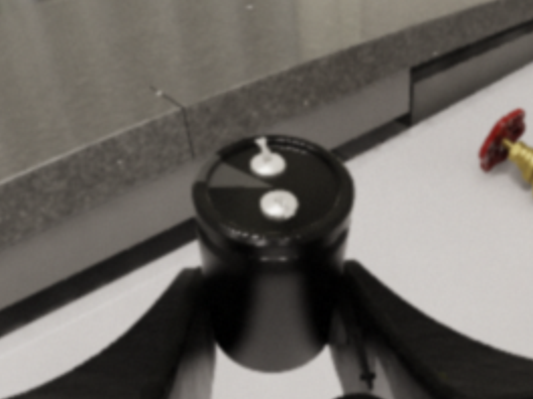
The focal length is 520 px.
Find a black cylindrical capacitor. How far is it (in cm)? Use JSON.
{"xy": [253, 271], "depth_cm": 8.2}
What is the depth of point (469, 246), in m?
0.30
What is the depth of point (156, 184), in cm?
31.8
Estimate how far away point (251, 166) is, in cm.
9.1
